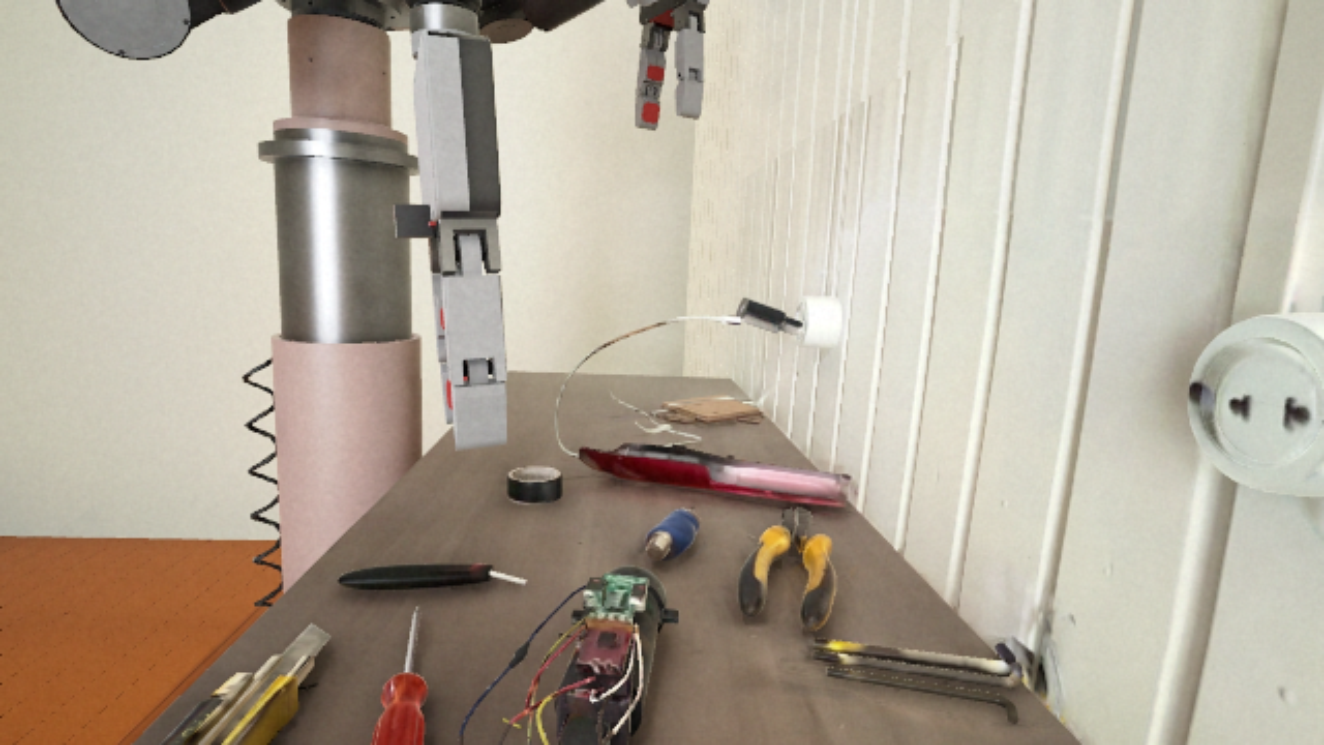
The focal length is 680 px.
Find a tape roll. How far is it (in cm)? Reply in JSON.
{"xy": [526, 483], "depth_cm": 56.9}
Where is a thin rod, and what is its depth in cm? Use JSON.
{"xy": [1014, 677], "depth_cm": 34.3}
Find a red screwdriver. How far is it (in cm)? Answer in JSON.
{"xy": [410, 692], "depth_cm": 29.6}
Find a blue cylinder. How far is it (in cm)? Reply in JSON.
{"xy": [683, 522], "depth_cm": 48.8}
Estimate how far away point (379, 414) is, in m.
0.745
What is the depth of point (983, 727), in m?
0.315
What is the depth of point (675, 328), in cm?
216.2
